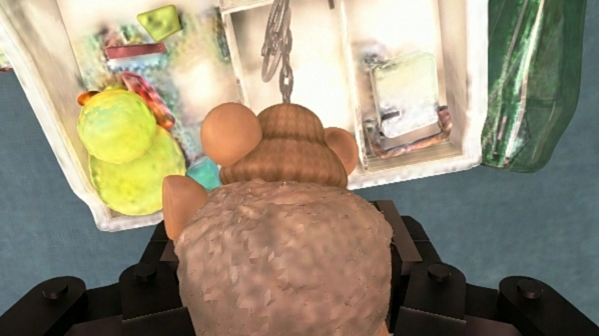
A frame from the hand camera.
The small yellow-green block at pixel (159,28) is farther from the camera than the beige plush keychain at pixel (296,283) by 146 millimetres.
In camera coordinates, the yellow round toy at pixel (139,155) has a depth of 243 millimetres.
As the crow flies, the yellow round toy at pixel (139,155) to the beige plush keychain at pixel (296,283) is 159 millimetres.
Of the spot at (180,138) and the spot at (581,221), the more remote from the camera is the spot at (581,221).
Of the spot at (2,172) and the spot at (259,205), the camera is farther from the spot at (2,172).
